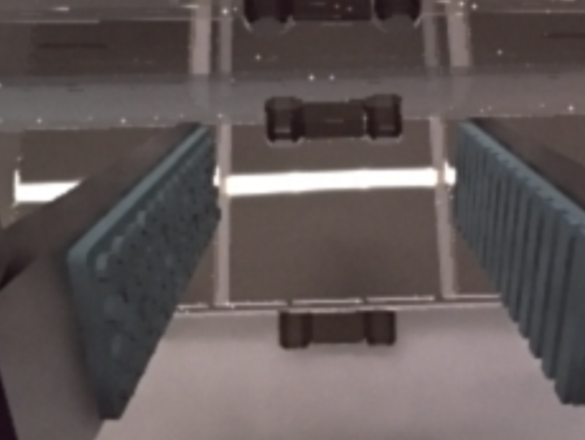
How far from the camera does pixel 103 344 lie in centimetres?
6.0

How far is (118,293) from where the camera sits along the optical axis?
63 millimetres

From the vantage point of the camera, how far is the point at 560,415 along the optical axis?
0.532ft

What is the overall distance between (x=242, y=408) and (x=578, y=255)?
0.449 ft

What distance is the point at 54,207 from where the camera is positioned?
2.58 inches

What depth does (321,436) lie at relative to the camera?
168mm

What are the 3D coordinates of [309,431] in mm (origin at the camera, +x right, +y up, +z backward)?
(7, -66, -168)

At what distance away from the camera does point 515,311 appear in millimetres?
75

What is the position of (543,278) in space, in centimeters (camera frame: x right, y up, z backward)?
(3.3, -0.7, -6.4)

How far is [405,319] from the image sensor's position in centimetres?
17.0

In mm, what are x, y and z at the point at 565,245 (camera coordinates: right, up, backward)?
(32, -3, -57)

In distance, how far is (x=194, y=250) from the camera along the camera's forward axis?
9.5cm

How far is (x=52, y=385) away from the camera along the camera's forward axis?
0.053 meters
